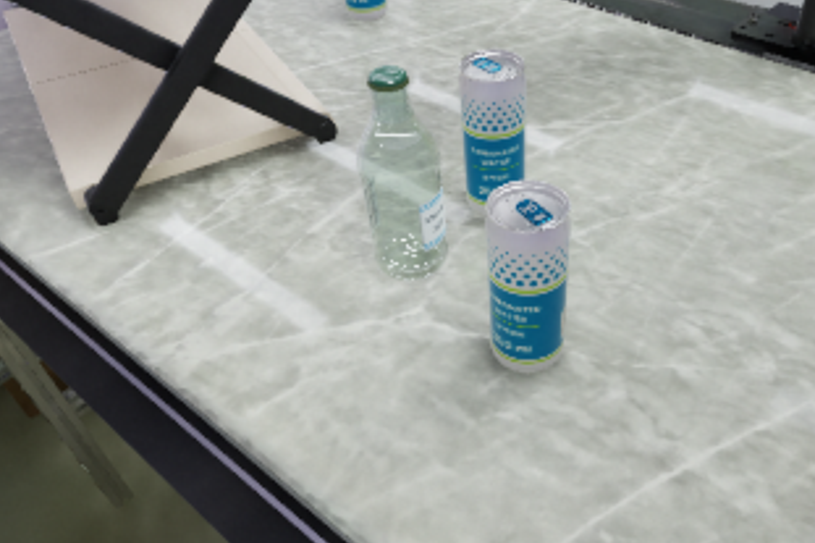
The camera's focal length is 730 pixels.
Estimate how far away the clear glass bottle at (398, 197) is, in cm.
54.3
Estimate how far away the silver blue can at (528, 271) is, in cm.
51.6
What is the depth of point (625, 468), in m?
0.466
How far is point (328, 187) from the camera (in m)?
0.690
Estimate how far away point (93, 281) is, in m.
0.603
